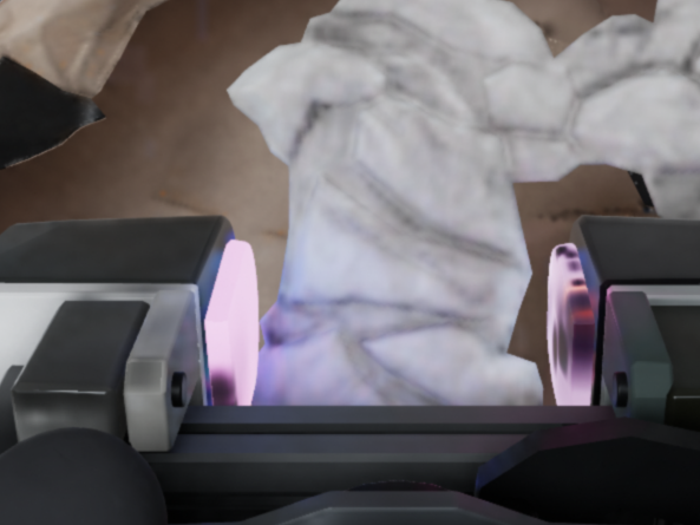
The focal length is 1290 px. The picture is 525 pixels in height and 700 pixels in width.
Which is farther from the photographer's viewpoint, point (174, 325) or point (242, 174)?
point (242, 174)

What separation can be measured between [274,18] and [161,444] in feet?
0.738

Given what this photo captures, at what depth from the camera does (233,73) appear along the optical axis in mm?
330

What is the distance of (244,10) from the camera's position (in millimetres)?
335

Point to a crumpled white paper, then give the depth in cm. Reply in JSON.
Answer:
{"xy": [410, 256], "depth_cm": 16.4}

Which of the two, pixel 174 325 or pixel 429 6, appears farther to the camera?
pixel 429 6

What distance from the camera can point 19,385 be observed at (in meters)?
0.120

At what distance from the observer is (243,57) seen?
0.331 metres

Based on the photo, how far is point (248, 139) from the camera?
0.324m

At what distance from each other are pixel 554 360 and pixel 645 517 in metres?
0.033

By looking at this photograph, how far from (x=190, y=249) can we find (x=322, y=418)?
2.8 cm

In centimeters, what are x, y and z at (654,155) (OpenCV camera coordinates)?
(4.0, -1.4, 16.6)

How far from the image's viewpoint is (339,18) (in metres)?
0.174

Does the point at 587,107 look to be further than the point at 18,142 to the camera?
No

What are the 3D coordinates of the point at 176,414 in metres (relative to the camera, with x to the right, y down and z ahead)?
(-0.017, 0.015, 0.126)

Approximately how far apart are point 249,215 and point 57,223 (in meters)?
0.162

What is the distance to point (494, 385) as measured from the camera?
0.518ft

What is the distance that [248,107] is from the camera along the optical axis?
0.172 m
